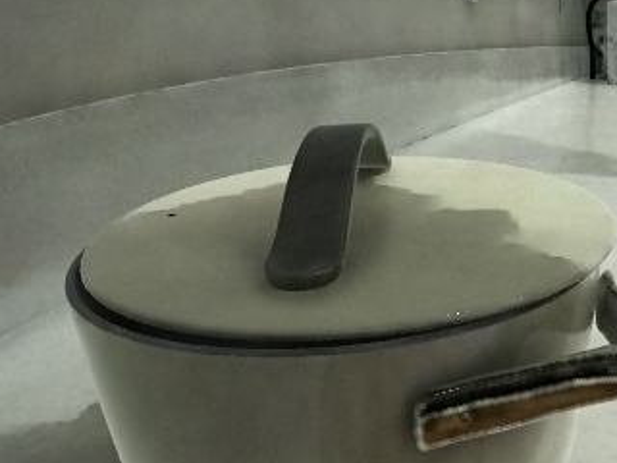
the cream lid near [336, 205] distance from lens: 18.3 centimeters.
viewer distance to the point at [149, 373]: 15.2 centimeters.
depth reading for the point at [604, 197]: 63.5 centimeters.
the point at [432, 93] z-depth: 109.2 centimeters.
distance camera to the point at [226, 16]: 66.3 centimeters.
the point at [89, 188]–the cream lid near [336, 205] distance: 36.2 centimeters.
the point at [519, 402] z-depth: 13.8 centimeters.
